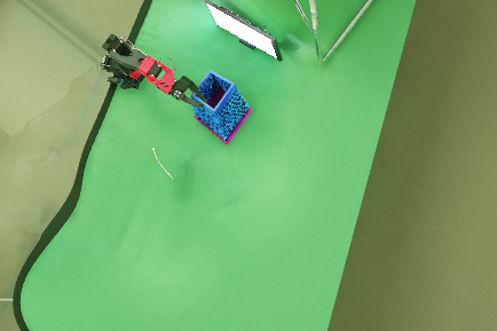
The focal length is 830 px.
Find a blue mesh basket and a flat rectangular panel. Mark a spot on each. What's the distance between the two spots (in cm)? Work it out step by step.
Blue mesh basket: at (221, 102), depth ~ 233.6 cm
Flat rectangular panel: at (266, 45), depth ~ 245.3 cm
Gap across the image ~ 21.4 cm
Depth gap = 245.3 - 233.6 = 11.7 cm
Total distance = sqrt(gap across the image**2 + depth gap**2) = sqrt(21.4**2 + 11.7**2) = 24.4 cm
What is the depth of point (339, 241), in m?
2.31
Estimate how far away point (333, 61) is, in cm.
248.6
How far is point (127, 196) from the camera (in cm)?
248.8
